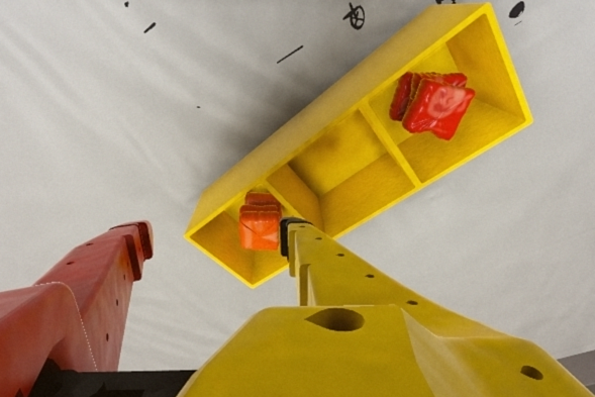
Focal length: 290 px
Along where the gripper points, the separation between its tips and the red candy at pixel (440, 105) is 0.029 metres.
Along where the gripper points, the separation between its tips and the point at (470, 244) is 0.086 metres.
Along where the gripper points, the separation between its tips and the point at (557, 11) is 0.052 metres.
Along where the gripper points, the separation between its tips and the point at (15, 150) is 0.068 metres.
Pointing the fingers straight at the point at (15, 150) calls for a shift of 0.129 metres to the left and 0.016 metres up.
Lining up the fingers on the point at (470, 244) means moving them 0.140 metres to the right and 0.050 metres down.
